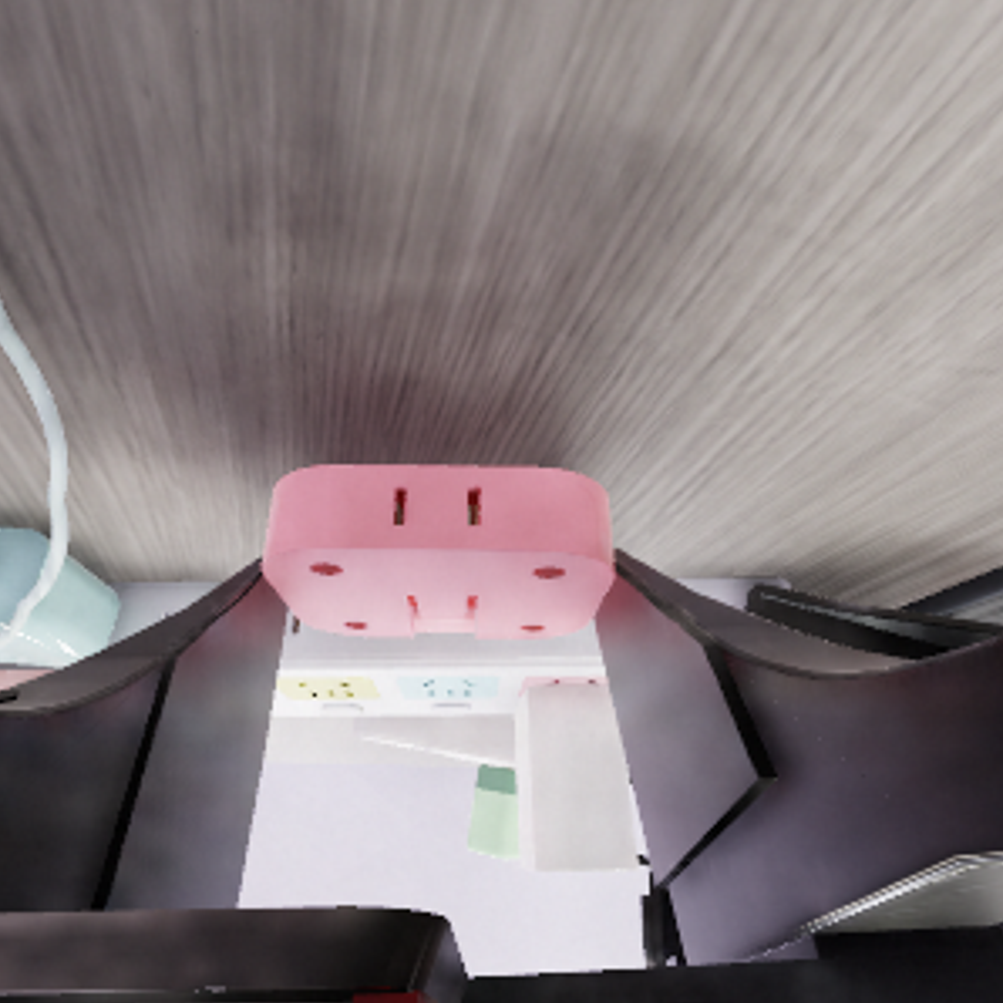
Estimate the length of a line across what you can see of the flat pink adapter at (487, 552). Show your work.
Physical span ≈ 5.9 cm
Opposite edges: (265, 547), (612, 555)
Span in pixels = √((612 − 265)² + (555 − 547)²) = 347 px
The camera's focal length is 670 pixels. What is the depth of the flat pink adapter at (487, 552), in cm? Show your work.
Depth = focal length × physical span / span in pixels = 670 × 5.9 / 347 = 11.4 cm
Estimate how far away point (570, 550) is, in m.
0.112
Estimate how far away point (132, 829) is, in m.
0.078
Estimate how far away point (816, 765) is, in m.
0.066
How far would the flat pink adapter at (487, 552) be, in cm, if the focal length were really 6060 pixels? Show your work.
Depth = focal length × physical span / span in pixels = 6060 × 5.9 / 347 = 103.0 cm
